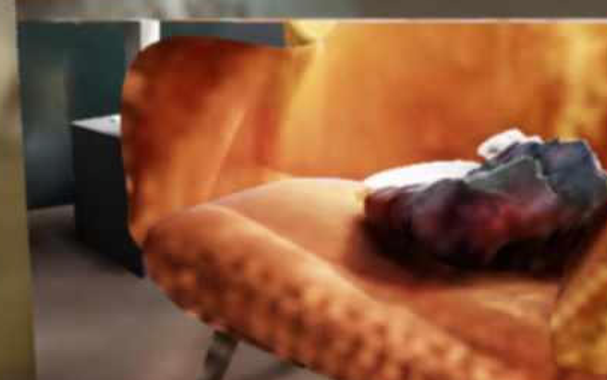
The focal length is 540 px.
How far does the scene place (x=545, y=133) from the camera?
836 mm

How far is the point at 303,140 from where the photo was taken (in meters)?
0.908

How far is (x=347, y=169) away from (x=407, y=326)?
20.23 inches

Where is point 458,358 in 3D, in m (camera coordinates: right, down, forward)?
(0.120, 0.130, 0.440)

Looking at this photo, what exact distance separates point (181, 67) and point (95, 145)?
2.913 ft

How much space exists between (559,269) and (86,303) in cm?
107.2

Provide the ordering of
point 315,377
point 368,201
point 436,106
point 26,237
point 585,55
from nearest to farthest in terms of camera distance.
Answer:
point 26,237 < point 368,201 < point 585,55 < point 436,106 < point 315,377

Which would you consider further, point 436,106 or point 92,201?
point 92,201

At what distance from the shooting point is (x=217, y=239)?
2.042ft

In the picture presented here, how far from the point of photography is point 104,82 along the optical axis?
6.409 ft

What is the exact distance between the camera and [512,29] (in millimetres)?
879

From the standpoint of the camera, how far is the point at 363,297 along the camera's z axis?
511mm

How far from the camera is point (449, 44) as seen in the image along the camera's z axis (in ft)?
3.055

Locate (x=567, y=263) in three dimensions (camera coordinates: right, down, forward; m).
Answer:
(0.294, 0.080, 0.635)

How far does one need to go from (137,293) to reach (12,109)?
1.082 meters

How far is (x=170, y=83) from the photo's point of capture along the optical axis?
0.698m

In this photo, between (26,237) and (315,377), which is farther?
(315,377)
